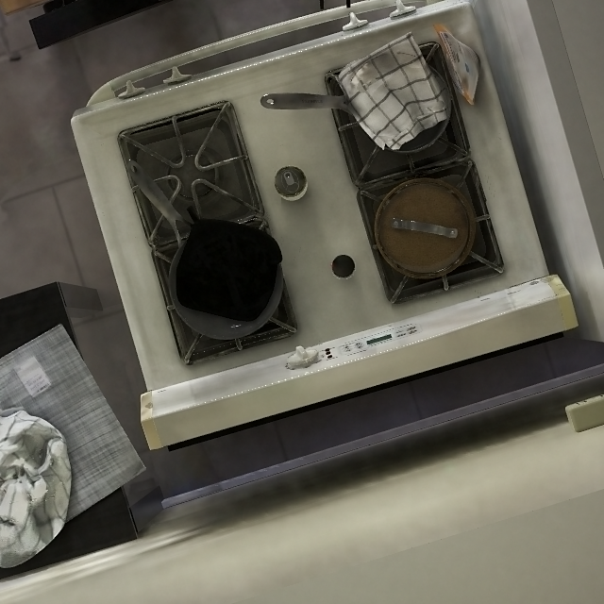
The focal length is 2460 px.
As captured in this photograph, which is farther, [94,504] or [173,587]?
[94,504]

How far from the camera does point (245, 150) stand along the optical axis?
14.614 feet

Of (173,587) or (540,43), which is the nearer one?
(173,587)

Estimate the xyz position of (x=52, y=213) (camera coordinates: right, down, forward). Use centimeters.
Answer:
(-54.6, -19.3, 537.5)

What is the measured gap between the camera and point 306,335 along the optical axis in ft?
14.63

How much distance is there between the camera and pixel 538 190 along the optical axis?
453.2cm

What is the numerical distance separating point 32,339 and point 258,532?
91.0cm

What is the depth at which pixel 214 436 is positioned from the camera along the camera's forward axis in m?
4.48

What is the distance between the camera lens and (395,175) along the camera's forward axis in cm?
444.8

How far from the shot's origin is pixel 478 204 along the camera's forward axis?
4.47m

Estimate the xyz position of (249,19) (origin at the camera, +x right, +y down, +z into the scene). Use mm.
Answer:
(-114, -617, 5369)

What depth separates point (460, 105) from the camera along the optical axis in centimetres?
445.6

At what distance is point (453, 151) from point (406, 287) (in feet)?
0.86

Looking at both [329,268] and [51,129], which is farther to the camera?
[51,129]

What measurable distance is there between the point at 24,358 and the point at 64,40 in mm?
932

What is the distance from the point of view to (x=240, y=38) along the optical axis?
4591 mm

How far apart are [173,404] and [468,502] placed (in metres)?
1.03
